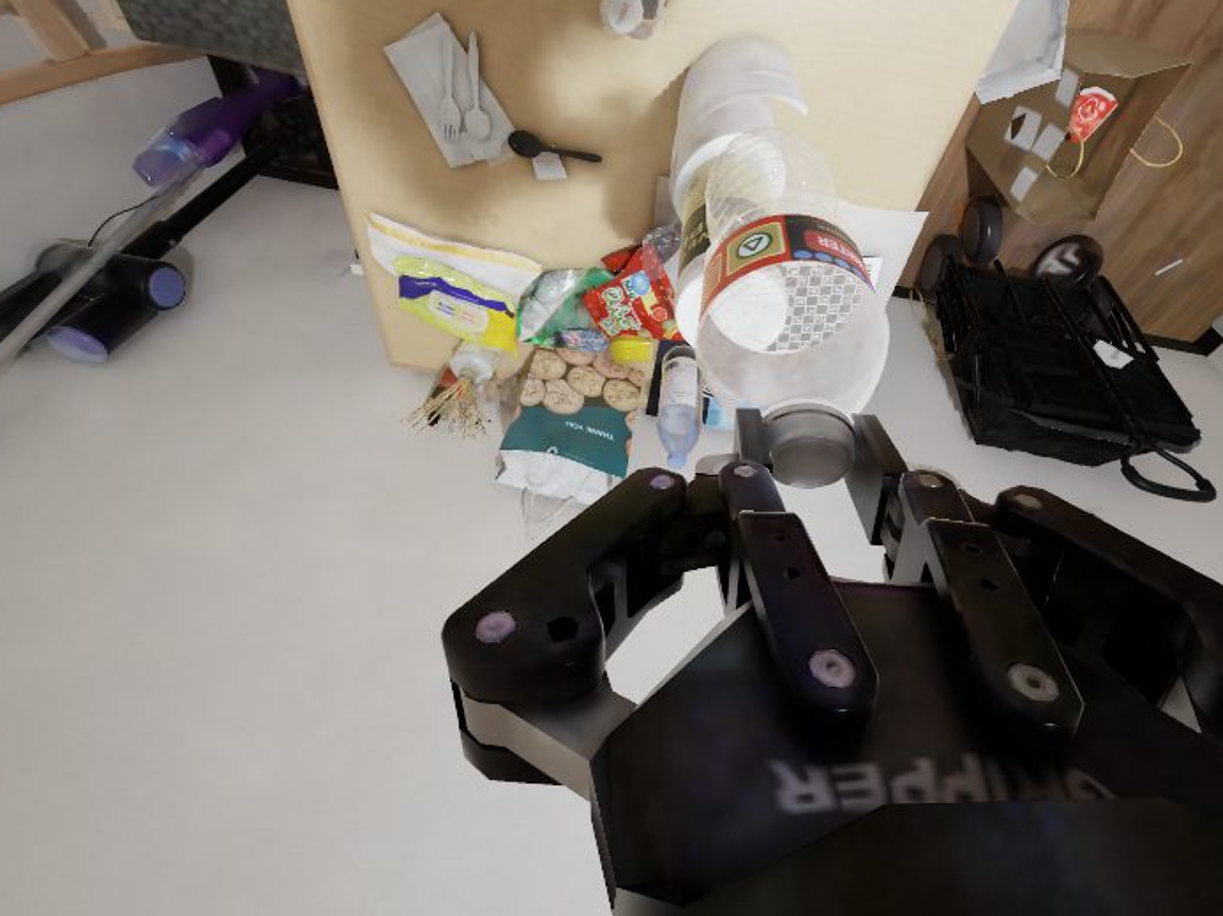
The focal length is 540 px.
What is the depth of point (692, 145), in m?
0.547
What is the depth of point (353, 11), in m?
0.694
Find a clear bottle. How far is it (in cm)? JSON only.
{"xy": [759, 311], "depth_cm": 16.9}
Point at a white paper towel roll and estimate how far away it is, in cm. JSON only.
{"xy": [750, 73], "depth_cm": 54.4}
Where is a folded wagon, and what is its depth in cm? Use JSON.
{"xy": [1017, 406], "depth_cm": 112.2}
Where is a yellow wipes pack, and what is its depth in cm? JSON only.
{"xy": [465, 316], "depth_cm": 98.0}
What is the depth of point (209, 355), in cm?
109.3
